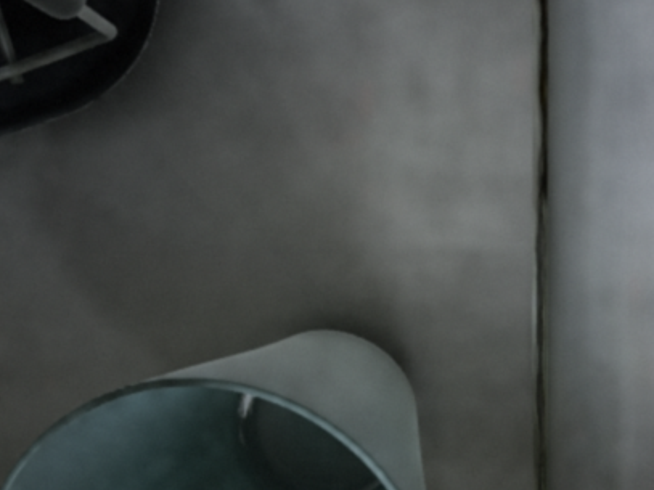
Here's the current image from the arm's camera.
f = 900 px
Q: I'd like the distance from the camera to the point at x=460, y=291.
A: 27.9 cm
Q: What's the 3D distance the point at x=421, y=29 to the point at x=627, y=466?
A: 14.5 cm
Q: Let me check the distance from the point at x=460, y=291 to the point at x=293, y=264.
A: 5.4 cm
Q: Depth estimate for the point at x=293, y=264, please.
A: 28.9 cm
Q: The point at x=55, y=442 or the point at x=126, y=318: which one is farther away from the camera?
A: the point at x=126, y=318
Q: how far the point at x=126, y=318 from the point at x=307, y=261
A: 6.5 cm
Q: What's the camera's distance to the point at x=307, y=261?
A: 28.8 cm
